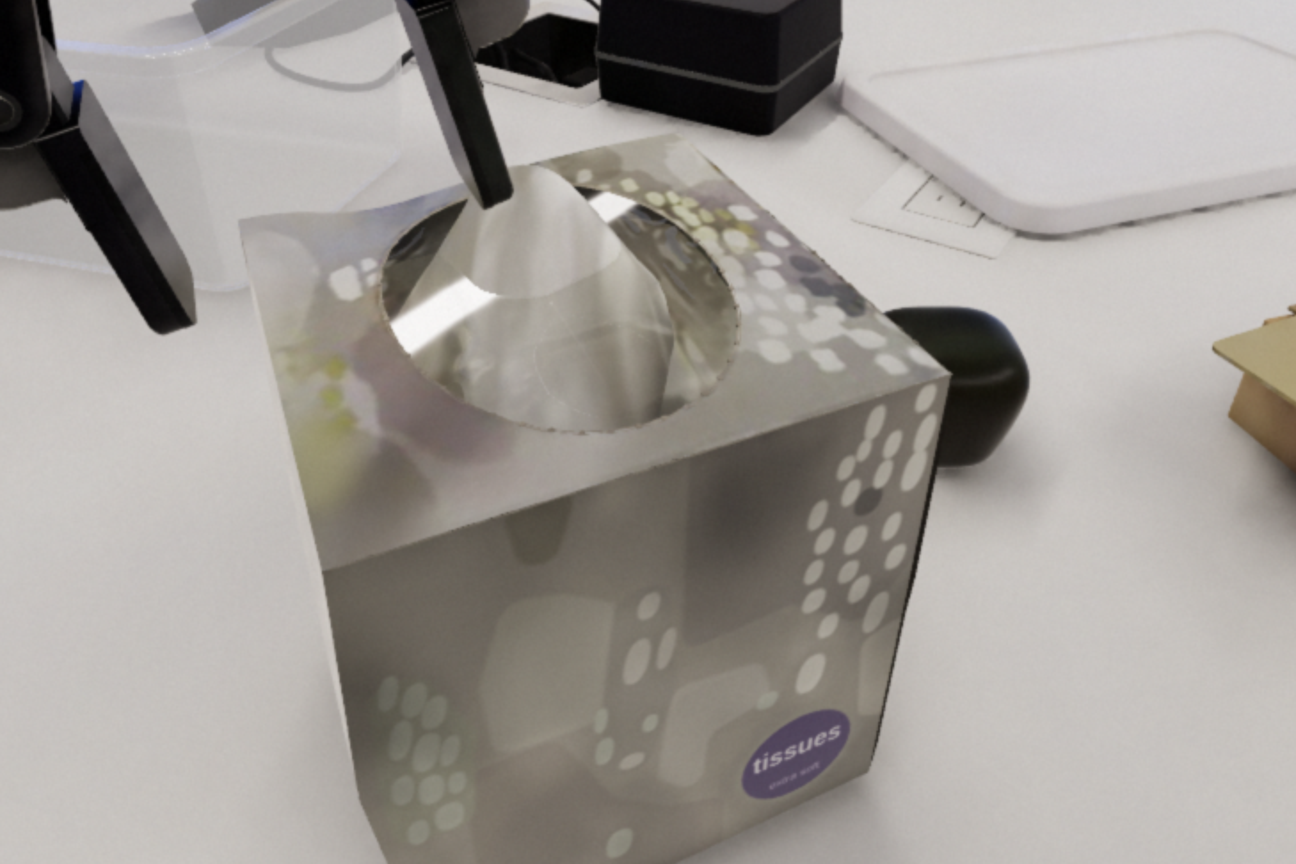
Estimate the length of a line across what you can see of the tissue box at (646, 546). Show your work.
True size ≈ 16.4 cm
Edges: (561, 156), (712, 846)
Size in the image = √((712 - 561)² + (846 - 156)²) = 706 px
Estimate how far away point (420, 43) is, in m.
0.162
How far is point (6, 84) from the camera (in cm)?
13.2
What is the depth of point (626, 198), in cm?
23.1
